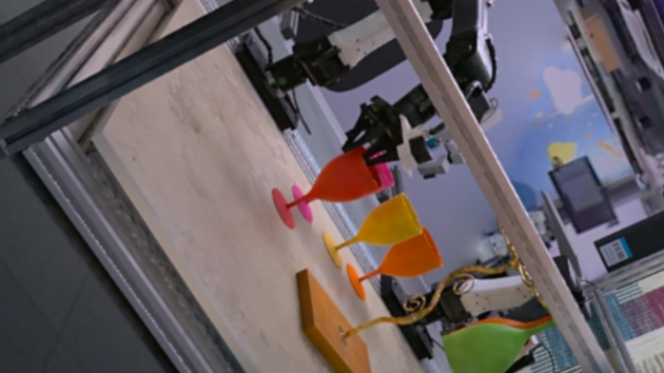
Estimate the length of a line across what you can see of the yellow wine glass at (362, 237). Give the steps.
Real span ≈ 18.1 cm
Opposite edges: (329, 254), (414, 211)
Apparent span = sqrt((414 - 329)^2 + (254 - 211)^2) = 95 px
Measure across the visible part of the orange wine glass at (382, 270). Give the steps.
Real span ≈ 17.9 cm
Opposite edges: (353, 285), (435, 245)
Apparent span = sqrt((435 - 353)^2 + (285 - 245)^2) = 91 px
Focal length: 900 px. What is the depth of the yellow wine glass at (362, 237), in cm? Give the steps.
Depth = focal length * real span / apparent span = 900 * 18.1 / 95 = 171.5 cm
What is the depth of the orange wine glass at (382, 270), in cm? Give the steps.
Depth = focal length * real span / apparent span = 900 * 17.9 / 91 = 177.0 cm
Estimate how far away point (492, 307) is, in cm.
182.3
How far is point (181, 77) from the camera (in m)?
1.341
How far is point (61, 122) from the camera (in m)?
0.940
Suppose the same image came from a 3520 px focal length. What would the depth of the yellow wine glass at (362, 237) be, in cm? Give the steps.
Depth = focal length * real span / apparent span = 3520 * 18.1 / 95 = 670.7 cm
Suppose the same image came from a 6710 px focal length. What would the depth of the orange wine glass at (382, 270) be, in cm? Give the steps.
Depth = focal length * real span / apparent span = 6710 * 17.9 / 91 = 1319.9 cm
